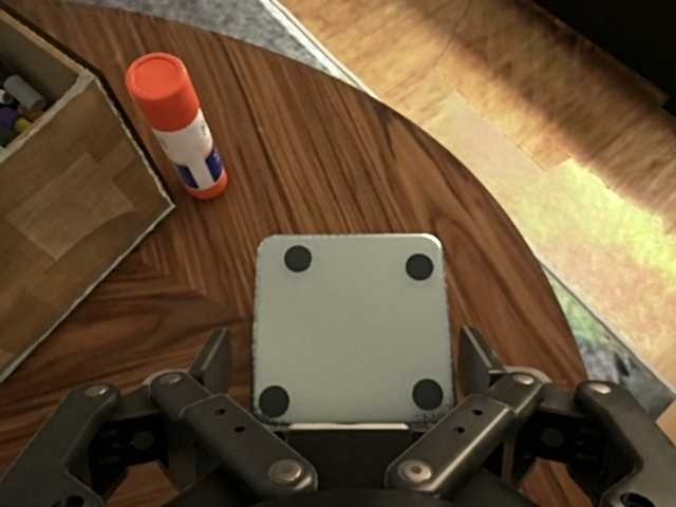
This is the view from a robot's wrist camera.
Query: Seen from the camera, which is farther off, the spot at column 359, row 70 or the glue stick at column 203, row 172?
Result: The spot at column 359, row 70
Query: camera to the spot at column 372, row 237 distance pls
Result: ~7.3 inches
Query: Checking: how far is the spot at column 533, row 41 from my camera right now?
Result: ~66.9 inches
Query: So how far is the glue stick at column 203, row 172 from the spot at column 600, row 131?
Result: ~63.0 inches
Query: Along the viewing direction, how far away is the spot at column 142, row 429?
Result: ~5.3 inches
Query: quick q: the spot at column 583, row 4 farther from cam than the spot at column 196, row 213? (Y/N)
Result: Y
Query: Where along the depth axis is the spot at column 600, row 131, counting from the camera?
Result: ~61.6 inches
